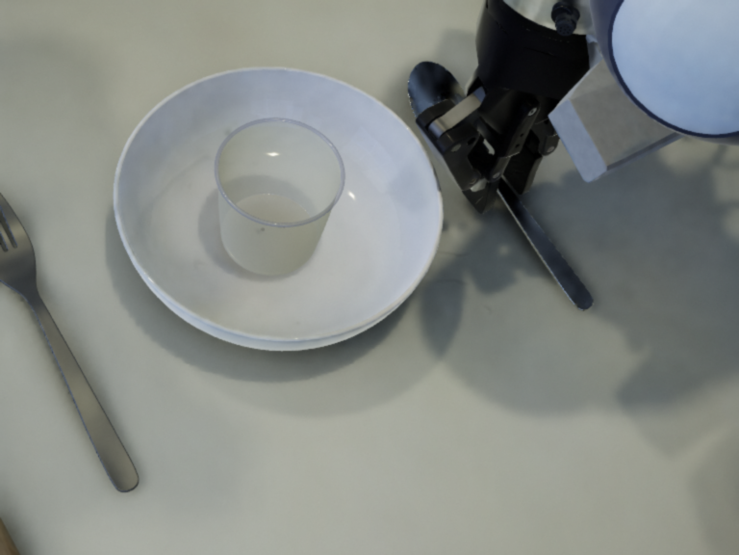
(1) what depth is the spot at (122, 394) at
Solution: 65.1 centimeters
(2) How distant is the spoon at (575, 298) from the fork at (95, 423)?
Solution: 28.5 centimeters
(3) For this image, determine the depth of the translucent cup at (273, 161).
Solution: 69.1 centimeters
(4) Give me the direct distance from the spot at (63, 207) to the translucent cup at (273, 161).
Solution: 12.5 centimeters
(5) What's the z-distance of the fork at (95, 423) from the camera?
Solution: 63.6 centimeters
(6) What is the distance between the spot at (598, 441) and the spot at (679, 263), measured point to point?
Solution: 13.6 centimeters
